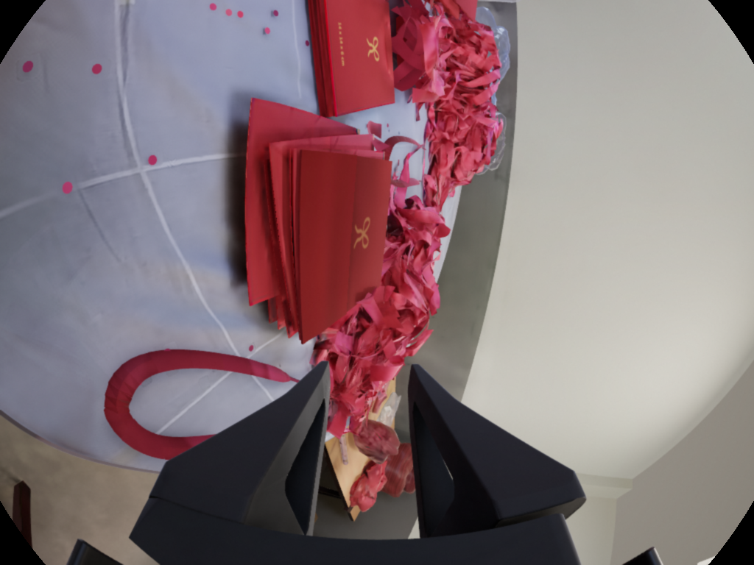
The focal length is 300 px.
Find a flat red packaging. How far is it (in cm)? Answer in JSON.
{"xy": [331, 239], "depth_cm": 22.3}
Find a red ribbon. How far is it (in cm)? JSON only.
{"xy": [122, 384], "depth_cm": 12.0}
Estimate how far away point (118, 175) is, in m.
0.10
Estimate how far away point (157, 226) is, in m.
0.14
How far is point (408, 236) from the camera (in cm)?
41.7
